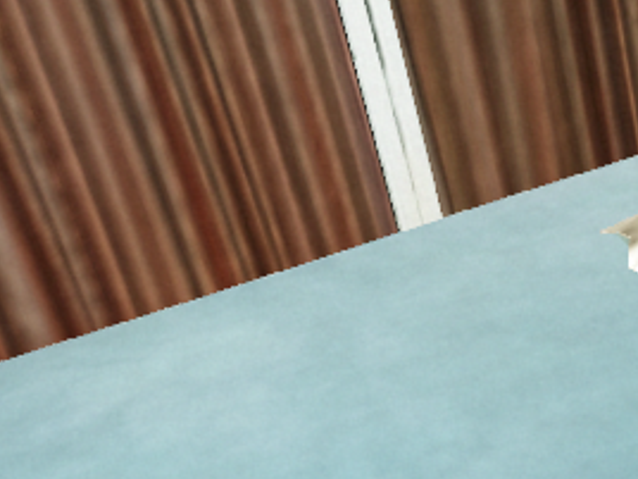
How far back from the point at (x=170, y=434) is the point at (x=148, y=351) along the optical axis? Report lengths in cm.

10.3 cm

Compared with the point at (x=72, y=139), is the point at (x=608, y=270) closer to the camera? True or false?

true

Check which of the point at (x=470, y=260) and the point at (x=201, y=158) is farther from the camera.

the point at (x=201, y=158)

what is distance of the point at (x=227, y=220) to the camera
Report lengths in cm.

87.0 cm

